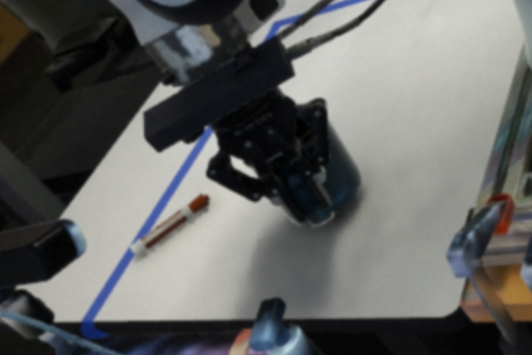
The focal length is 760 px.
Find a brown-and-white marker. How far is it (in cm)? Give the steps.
Pixel: (156, 234)
Edge pixels: (132, 252), (191, 209)
Apparent size = sqrt((191 - 132)^2 + (252 - 209)^2) = 73 px
Physical size ≈ 9.3 cm
Depth = focal length * physical size / apparent size = 760 * 9.3 / 73 = 96.8 cm
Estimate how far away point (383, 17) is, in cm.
110.9
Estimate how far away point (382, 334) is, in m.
1.272
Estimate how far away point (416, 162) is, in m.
0.816
